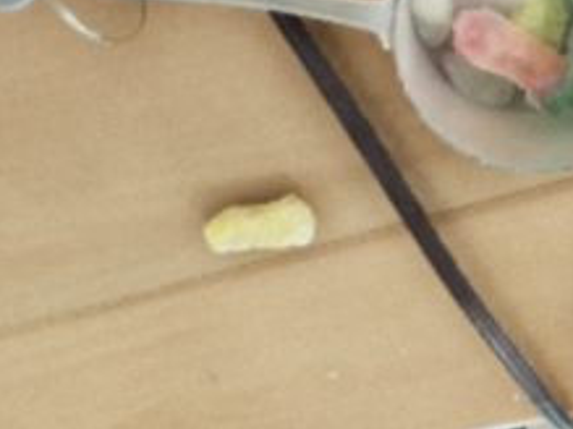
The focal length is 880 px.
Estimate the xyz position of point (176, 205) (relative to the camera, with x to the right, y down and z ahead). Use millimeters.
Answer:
(-28, -3, 242)

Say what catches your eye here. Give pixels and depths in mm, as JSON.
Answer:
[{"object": "red-orange sweet", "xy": [487, 48], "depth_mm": 191}, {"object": "black power cord", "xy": [346, 119], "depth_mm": 199}]

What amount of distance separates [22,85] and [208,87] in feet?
0.151

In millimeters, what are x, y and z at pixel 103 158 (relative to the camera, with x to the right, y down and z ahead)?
(-46, -15, 238)

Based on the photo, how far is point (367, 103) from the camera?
21.5 cm

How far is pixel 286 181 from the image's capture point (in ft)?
0.761

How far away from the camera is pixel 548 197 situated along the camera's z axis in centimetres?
22.0

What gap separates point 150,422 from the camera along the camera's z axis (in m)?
0.289

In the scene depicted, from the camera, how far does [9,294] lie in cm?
27.0

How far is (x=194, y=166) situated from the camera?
0.235 metres

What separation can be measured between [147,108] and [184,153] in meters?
0.015

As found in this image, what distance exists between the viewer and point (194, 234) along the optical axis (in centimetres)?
24.7

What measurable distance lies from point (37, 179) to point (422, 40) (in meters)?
0.110

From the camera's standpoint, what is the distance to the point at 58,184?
0.245m
